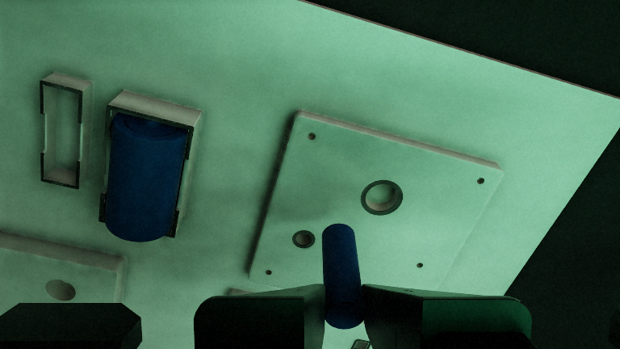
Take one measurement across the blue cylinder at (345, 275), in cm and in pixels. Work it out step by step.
True size ≈ 1.6 cm
Edges: (323, 277), (359, 275)
Apparent size = √((359 − 323)² + (277 − 275)²) = 36 px
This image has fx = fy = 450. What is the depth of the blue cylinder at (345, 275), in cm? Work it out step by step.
Distance = focal length × true size ÷ apparent size = 450 × 1.6 ÷ 36 = 20.0 cm
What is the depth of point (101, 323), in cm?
10.1
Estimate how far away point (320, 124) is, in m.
0.21
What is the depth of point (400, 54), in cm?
20.7
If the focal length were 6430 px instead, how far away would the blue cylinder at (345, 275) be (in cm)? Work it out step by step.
Distance = focal length × true size ÷ apparent size = 6430 × 1.6 ÷ 36 = 285.8 cm
